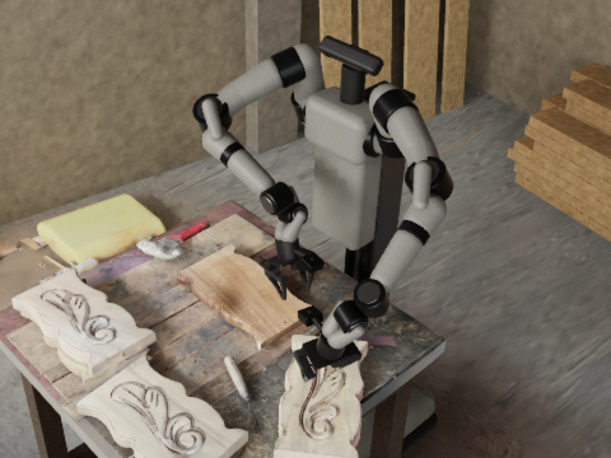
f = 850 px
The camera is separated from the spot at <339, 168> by 2.15m.
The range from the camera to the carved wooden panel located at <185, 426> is 1.78m.
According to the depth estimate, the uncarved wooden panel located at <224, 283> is 2.15m from the camera.
